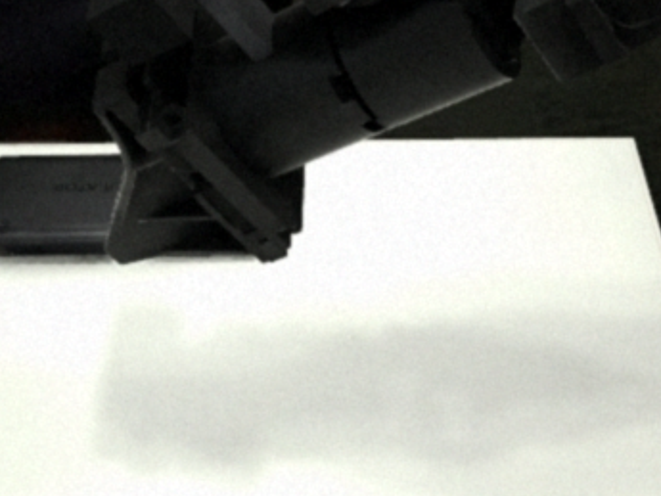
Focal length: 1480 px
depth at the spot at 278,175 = 58 cm.
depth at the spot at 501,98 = 220 cm.
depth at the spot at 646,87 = 223 cm.
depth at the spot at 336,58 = 53 cm.
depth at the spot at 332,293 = 93 cm.
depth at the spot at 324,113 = 53 cm.
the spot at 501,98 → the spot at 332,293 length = 131 cm.
